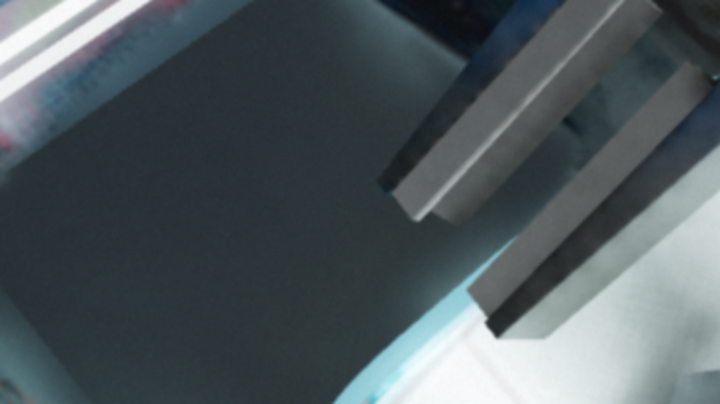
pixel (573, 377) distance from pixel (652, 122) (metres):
0.064
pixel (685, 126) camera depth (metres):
0.238
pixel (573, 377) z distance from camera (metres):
0.281
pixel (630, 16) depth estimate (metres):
0.262
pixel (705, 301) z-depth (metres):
0.287
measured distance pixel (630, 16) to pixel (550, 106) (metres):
0.024
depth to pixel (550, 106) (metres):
0.271
